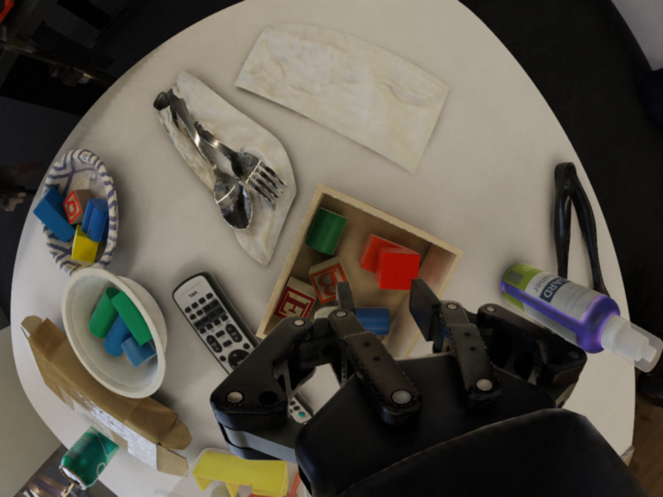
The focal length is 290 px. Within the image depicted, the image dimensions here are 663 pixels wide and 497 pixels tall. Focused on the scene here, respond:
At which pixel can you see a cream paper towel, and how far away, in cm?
[361,91], 25.0 cm

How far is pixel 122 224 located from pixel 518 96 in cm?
47.9

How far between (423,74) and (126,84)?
1.105 feet

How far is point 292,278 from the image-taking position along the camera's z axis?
273mm

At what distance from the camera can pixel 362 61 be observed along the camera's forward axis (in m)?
0.243

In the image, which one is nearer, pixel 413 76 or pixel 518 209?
pixel 413 76

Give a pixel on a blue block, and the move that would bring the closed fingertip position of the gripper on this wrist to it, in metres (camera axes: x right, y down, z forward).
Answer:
(53, 209), offset (-0.344, -0.071, 0.047)

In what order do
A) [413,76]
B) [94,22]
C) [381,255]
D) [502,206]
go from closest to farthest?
[381,255] < [413,76] < [502,206] < [94,22]

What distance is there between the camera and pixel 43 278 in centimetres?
28.1

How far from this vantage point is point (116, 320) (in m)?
0.262

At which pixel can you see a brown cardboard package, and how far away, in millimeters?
(59, 365), 234 millimeters

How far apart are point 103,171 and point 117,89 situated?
0.118 m

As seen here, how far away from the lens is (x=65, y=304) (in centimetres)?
22.5

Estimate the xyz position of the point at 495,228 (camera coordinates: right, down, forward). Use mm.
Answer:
(177, -22, 278)

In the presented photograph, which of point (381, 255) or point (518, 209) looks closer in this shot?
point (381, 255)

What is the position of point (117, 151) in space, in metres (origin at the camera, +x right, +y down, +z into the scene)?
(-0.247, -0.112, 0.257)

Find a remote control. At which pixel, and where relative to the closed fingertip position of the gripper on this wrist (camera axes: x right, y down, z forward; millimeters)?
(231,345), offset (-131, 72, 101)

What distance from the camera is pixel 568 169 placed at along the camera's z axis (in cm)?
25.8

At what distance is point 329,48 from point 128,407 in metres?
0.466

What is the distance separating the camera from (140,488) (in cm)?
36.0

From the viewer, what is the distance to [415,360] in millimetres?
94

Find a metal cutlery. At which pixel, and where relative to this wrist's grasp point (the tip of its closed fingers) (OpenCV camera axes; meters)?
(236,217), offset (-0.117, -0.056, 0.086)
